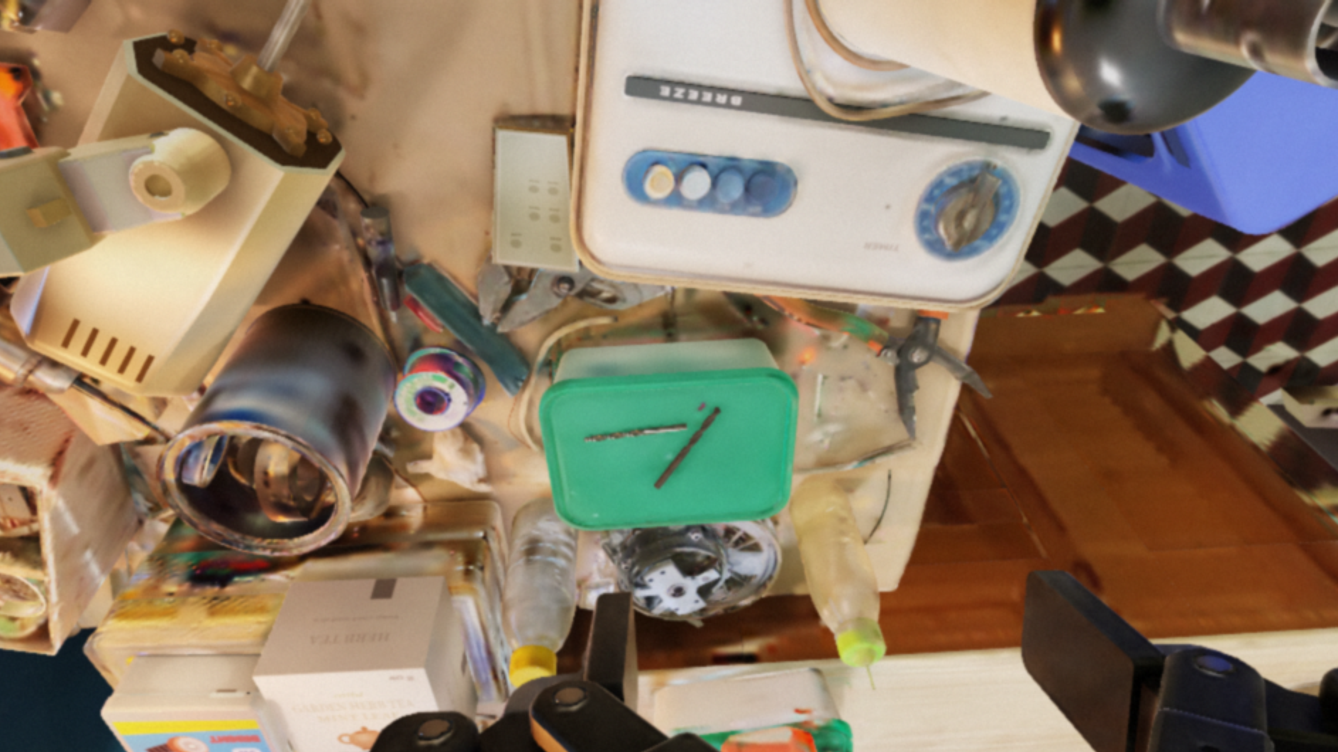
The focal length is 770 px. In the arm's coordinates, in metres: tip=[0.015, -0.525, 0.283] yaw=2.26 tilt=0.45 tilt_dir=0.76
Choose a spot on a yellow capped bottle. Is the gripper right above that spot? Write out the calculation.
Yellow capped bottle: pixel (545, 568)
Spot straight below the gripper: (695, 138)
Error right in the picture ≈ -0.118 m
Error up in the picture ≈ -0.290 m
Picture right, in the arm's axes = (cos(yaw), sin(yaw)) = (cos(2.26), sin(2.26)) = (-0.636, 0.772)
Picture up, in the arm's axes = (-sin(yaw), cos(yaw)) = (-0.772, -0.636)
Move = error right * picture right + error up * picture up = -0.118 * (-0.636, 0.772) + (-0.290) * (-0.772, -0.636) = (0.299, 0.093) m
Target = tip + move = (0.015, -0.525) + (0.299, 0.093) = (0.314, -0.432) m
Length of the move = sqrt(0.299^2 + 0.093^2) = 0.313 m
Lined up (within 0.02 m)? 0.313 >= 0.02, so no
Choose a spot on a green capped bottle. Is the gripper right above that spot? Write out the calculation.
Green capped bottle: pixel (826, 514)
Spot straight below the gripper: (695, 138)
Error right in the picture ≈ 0.098 m
Error up in the picture ≈ -0.293 m
Picture right, in the arm's axes = (cos(yaw), sin(yaw)) = (cos(2.26), sin(2.26)) = (-0.636, 0.772)
Picture up, in the arm's axes = (-sin(yaw), cos(yaw)) = (-0.772, -0.636)
Move = error right * picture right + error up * picture up = 0.098 * (-0.636, 0.772) + (-0.293) * (-0.772, -0.636) = (0.164, 0.262) m
Target = tip + move = (0.015, -0.525) + (0.164, 0.262) = (0.179, -0.263) m
Length of the move = sqrt(0.164^2 + 0.262^2) = 0.309 m
Lined up (within 0.02 m)? 0.309 >= 0.02, so no
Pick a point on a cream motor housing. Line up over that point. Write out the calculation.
Cream motor housing: pixel (178, 268)
Spot straight below the gripper: (695, 138)
Error right in the picture ≈ -0.248 m
Error up in the picture ≈ -0.021 m
Picture right, in the arm's axes = (cos(yaw), sin(yaw)) = (cos(2.26), sin(2.26)) = (-0.636, 0.772)
Picture up, in the arm's axes = (-sin(yaw), cos(yaw)) = (-0.772, -0.636)
Move = error right * picture right + error up * picture up = -0.248 * (-0.636, 0.772) + (-0.021) * (-0.772, -0.636) = (0.174, -0.178) m
Target = tip + move = (0.015, -0.525) + (0.174, -0.178) = (0.189, -0.703) m
Length of the move = sqrt(0.174^2 + (-0.178)^2) = 0.249 m
Lined up before the move (within 0.02 m)? 0.249 >= 0.02, so no
